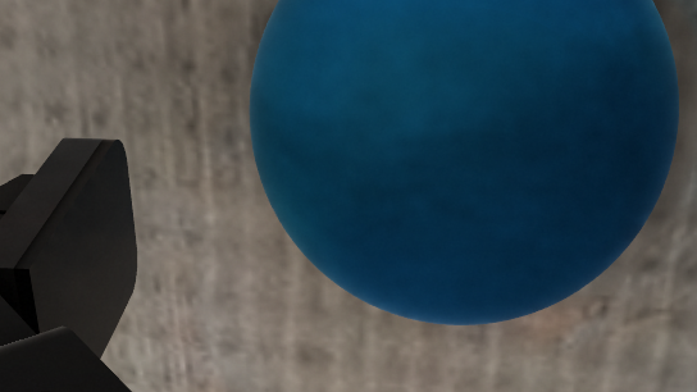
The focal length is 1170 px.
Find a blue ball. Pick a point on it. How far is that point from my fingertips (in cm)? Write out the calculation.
Where the fingertips would meet: at (455, 198), depth ≈ 15.8 cm
Blue ball: at (465, 60), depth ≈ 14.6 cm
Forward = object depth − fingertip depth = 14.6 − 15.8 = -1.2 cm
Right of the fingertips ≈ 0.1 cm
Down from the fingertips ≈ -1.6 cm
Total distance = √(forward² + right² + down²) = √((-1.2)² + 0.1² + (-1.6)²) = 2.0 cm
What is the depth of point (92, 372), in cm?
9.1
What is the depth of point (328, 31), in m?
0.153
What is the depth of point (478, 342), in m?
0.233
